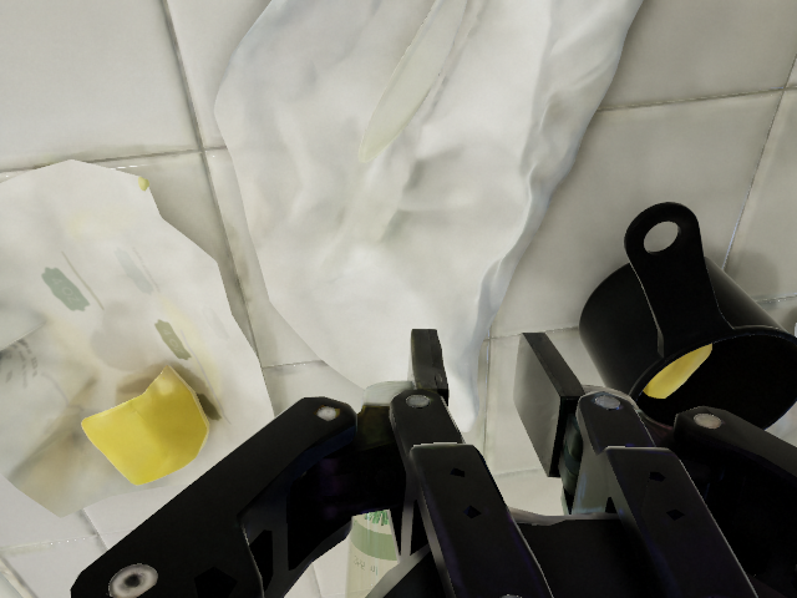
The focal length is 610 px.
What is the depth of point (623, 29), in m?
0.204
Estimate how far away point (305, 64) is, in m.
0.202
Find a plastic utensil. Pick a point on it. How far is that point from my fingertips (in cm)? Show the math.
Where the fingertips would meet: pixel (474, 363), depth ≈ 17.2 cm
Plastic utensil: pixel (435, 28), depth ≈ 19.9 cm
Ahead = object depth − fingertip depth = 19.9 − 17.2 = 2.7 cm
Right of the fingertips ≈ -0.9 cm
Down from the fingertips ≈ -10.6 cm
Distance = √(ahead² + right² + down²) = √(2.7² + (-0.9)² + (-10.6)²) = 11.0 cm
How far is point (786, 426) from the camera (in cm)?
35.7
